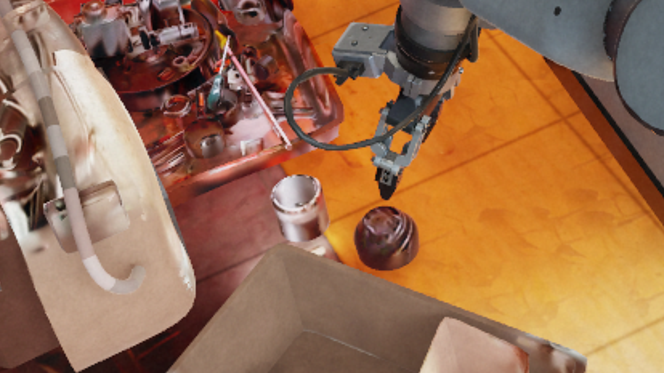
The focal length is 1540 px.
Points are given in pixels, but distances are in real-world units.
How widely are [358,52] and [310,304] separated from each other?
273 mm

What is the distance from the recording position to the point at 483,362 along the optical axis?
1.310m

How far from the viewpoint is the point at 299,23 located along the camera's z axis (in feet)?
5.788

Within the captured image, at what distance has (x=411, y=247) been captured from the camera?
150.1 cm

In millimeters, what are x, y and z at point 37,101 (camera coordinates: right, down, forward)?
(-212, -61, 1108)

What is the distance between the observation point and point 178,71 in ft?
5.754

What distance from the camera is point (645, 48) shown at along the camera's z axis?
0.848 metres

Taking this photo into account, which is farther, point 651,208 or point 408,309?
point 651,208

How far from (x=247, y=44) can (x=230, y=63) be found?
52 mm

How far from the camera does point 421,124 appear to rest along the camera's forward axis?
50.13 inches

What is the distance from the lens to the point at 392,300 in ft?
4.431

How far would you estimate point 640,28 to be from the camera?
0.854 metres

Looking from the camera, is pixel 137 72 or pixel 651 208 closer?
pixel 651 208

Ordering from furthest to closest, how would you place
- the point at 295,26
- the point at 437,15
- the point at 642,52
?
the point at 295,26, the point at 437,15, the point at 642,52

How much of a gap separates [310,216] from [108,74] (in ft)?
1.224

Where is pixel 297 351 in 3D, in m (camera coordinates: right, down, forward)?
(-0.032, 0.156, 1.452)

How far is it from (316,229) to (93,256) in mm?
504
